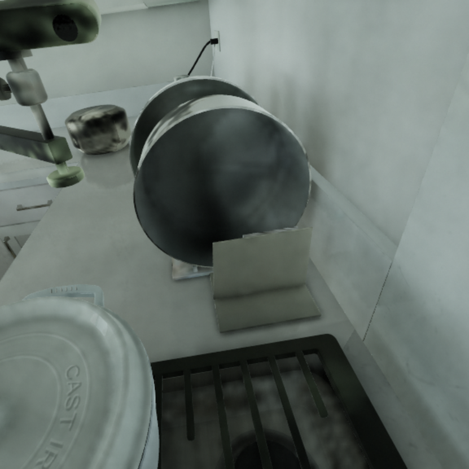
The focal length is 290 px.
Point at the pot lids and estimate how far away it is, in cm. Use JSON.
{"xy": [231, 185], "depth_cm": 57.7}
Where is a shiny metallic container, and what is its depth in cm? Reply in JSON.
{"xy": [107, 133], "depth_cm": 112.2}
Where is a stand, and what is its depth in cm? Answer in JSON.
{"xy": [245, 282], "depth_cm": 47.2}
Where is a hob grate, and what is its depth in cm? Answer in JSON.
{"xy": [384, 451], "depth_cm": 26.6}
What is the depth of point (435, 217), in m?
0.248
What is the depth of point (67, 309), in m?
0.281
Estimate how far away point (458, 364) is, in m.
0.248
